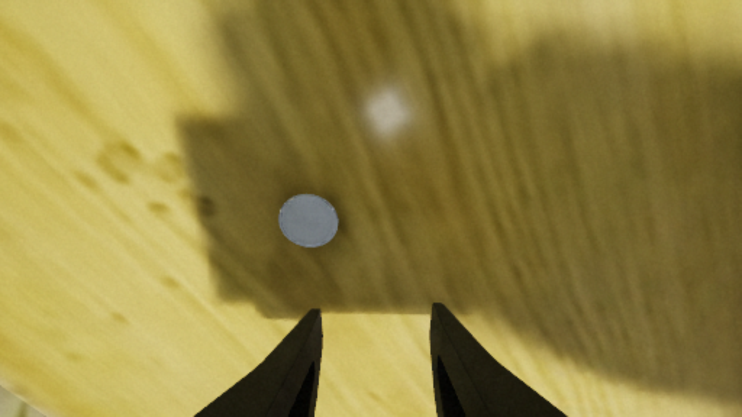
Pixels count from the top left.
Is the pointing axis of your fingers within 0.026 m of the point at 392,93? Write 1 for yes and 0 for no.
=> 0
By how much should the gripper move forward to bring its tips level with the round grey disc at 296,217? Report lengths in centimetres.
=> 2.0 cm
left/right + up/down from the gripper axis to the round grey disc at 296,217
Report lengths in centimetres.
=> left: 2.7 cm, up: 2.5 cm
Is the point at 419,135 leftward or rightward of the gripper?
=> right
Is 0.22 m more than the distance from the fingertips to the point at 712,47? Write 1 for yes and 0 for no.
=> 1
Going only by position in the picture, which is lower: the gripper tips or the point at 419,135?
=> the gripper tips
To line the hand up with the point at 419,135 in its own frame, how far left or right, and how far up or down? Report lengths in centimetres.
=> right: 1.2 cm, up: 5.2 cm
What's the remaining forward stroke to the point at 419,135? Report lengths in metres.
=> 0.023 m
